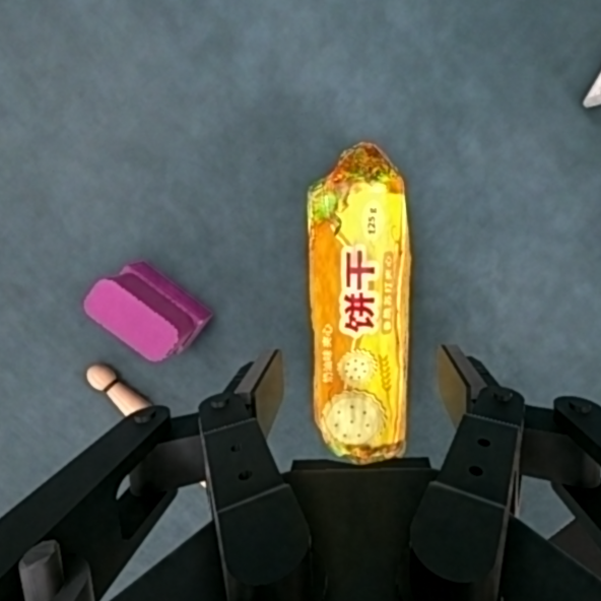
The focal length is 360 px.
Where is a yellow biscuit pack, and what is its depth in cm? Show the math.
Location: (353, 283)
Edge pixels: (310, 304), (407, 302)
Size in pixels = √((407 - 310)² + (304 - 302)²) = 97 px
Physical size ≈ 5.4 cm
Depth = focal length · physical size / size in pixels = 360 · 5.4 / 97 = 20.0 cm
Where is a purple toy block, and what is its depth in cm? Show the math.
Location: (139, 295)
Edge pixels: (104, 279), (190, 344)
Size in pixels = √((190 - 104)² + (344 - 279)²) = 108 px
Physical size ≈ 6.9 cm
Depth = focal length · physical size / size in pixels = 360 · 6.9 / 108 = 23.0 cm
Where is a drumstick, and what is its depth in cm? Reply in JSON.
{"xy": [101, 380], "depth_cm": 25.0}
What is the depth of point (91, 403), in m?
0.267
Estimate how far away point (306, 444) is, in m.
0.270
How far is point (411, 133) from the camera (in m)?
0.239
